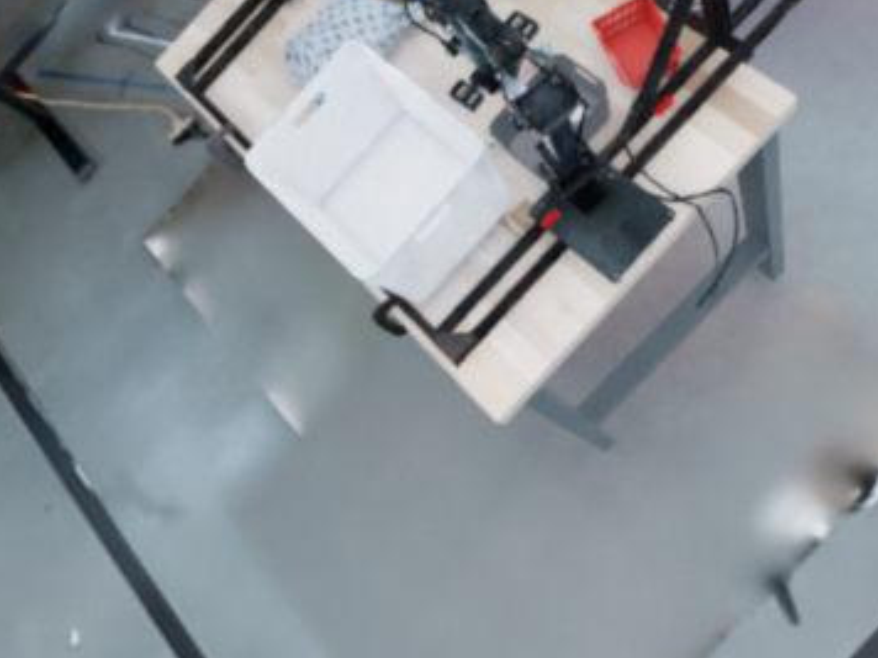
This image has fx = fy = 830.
Give me the width of the large white bin near (368, 198), please. -> 0.41 m.
How far back from the lens is the large white bin near (368, 198)? -> 1.62 m.
